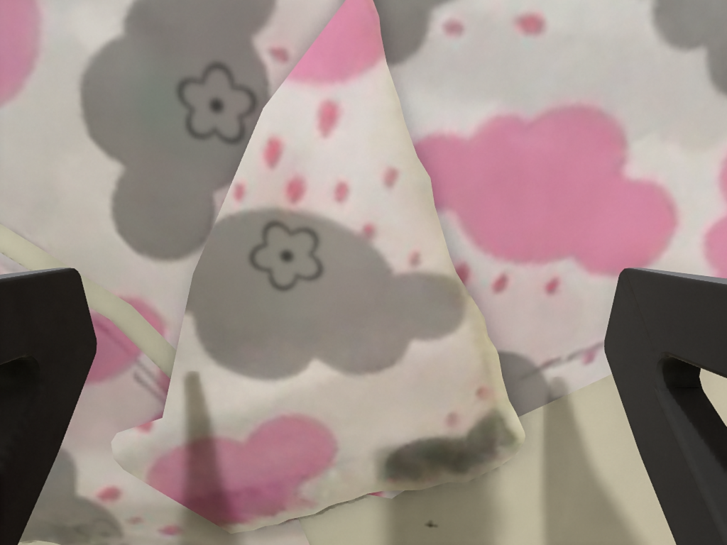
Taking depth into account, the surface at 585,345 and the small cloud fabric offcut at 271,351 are 0.071 m apart.
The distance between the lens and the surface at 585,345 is 0.128 m.
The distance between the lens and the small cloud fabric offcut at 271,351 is 0.124 m.
